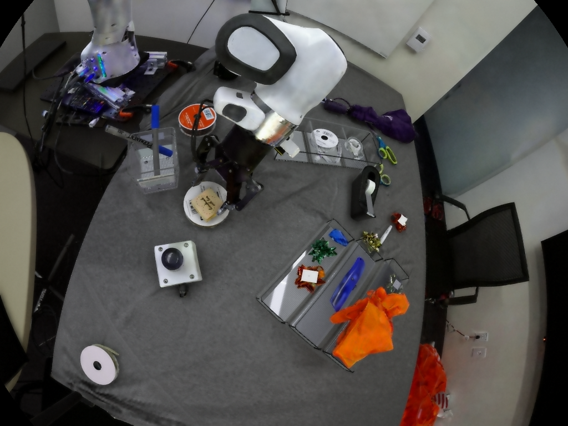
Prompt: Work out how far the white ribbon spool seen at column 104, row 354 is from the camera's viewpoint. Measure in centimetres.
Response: 27.1cm

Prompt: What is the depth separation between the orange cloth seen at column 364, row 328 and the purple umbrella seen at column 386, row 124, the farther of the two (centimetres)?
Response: 39.4cm

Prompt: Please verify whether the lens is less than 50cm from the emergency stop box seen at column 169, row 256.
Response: yes

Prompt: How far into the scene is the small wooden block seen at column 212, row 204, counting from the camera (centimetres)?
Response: 42.9cm

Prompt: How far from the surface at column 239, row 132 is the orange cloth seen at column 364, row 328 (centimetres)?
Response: 39.1cm

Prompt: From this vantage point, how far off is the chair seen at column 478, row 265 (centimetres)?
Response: 90.8cm

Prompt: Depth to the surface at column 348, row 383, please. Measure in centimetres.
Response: 42.0cm

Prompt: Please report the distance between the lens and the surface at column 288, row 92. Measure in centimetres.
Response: 26.7cm

